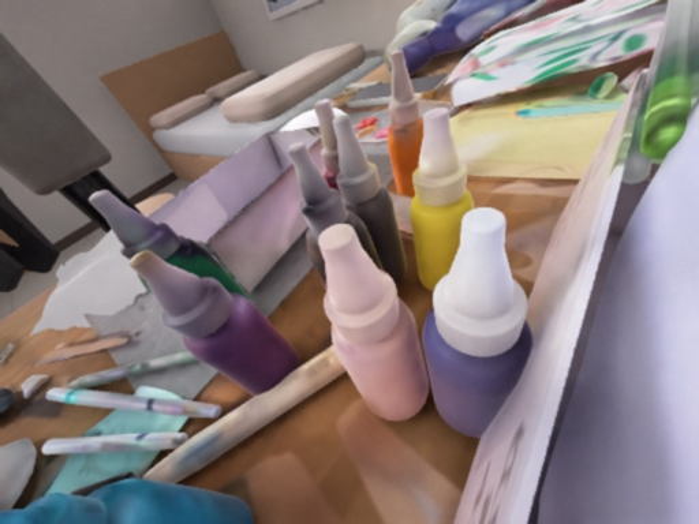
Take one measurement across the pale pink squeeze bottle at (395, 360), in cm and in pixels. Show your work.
Real size ~ 2.9 cm
Edges: (351, 379), (420, 350)
Apparent size = sqrt((420 - 351)**2 + (379 - 350)**2) = 75 px
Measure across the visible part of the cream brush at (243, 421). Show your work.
Real size ~ 1.4 cm
Edges: (235, 409), (251, 433)
Apparent size = sqrt((251 - 235)**2 + (433 - 409)**2) = 29 px
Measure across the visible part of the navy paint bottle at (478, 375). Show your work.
Real size ~ 2.6 cm
Edges: (427, 368), (518, 381)
Apparent size = sqrt((518 - 427)**2 + (381 - 368)**2) = 92 px
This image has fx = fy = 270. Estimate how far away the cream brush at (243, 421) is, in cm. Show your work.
Depth = focal length * real size / apparent size = 270 * 1.4 / 29 = 13.0 cm
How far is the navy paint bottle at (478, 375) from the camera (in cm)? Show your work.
Depth = focal length * real size / apparent size = 270 * 2.6 / 92 = 7.6 cm
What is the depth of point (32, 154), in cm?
54.3
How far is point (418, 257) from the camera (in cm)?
15.8
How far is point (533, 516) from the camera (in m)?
0.09
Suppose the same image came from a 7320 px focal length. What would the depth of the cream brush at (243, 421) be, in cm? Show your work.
Depth = focal length * real size / apparent size = 7320 * 1.4 / 29 = 353.4 cm
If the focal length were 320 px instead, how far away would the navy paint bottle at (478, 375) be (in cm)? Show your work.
Depth = focal length * real size / apparent size = 320 * 2.6 / 92 = 9.0 cm
